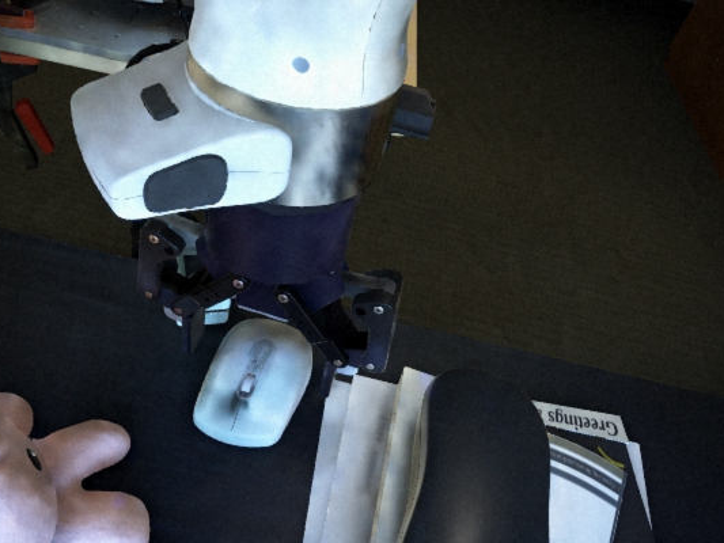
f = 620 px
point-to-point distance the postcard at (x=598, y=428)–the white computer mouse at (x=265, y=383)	9.3 in
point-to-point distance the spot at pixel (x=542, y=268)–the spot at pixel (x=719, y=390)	20.3 in
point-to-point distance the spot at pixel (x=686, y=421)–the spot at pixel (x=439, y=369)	7.5 in
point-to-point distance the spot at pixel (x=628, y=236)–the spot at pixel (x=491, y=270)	21.5 in
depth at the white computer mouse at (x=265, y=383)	14.9 in
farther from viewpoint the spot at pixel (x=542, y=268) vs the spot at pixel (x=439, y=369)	The spot at pixel (x=542, y=268)
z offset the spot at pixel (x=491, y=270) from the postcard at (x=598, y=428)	49.1 in
